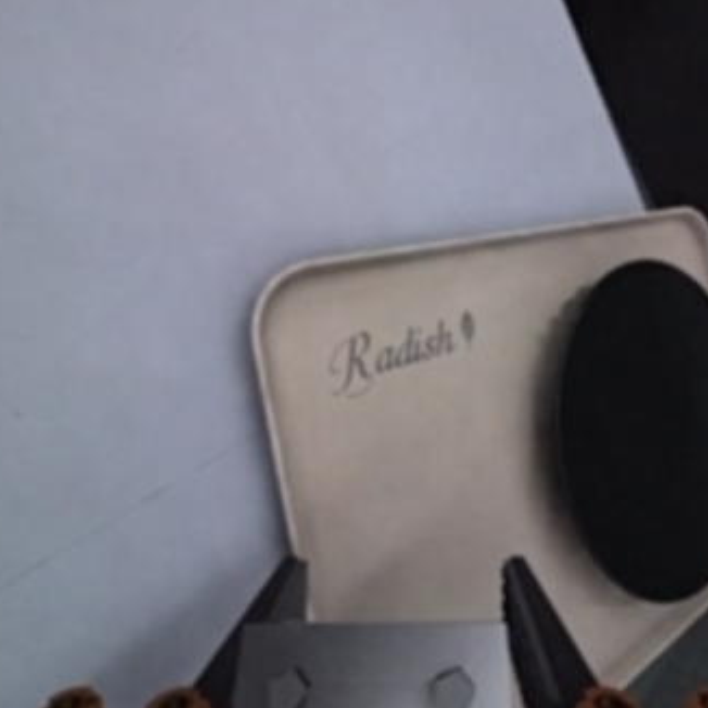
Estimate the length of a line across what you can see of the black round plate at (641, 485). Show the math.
Real size ≈ 20.5 cm
Edges: (654, 260), (654, 603)
Size in the image = 603 - 260 = 343 px
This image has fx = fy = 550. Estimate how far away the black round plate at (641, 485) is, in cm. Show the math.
Depth = focal length × real size / size in the image = 550 × 20.5 / 343 = 32.9 cm
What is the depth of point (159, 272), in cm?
22.8
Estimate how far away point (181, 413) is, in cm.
22.4
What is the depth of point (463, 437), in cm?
29.2
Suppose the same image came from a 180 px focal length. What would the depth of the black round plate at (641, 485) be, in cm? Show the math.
Depth = focal length × real size / size in the image = 180 × 20.5 / 343 = 10.8 cm
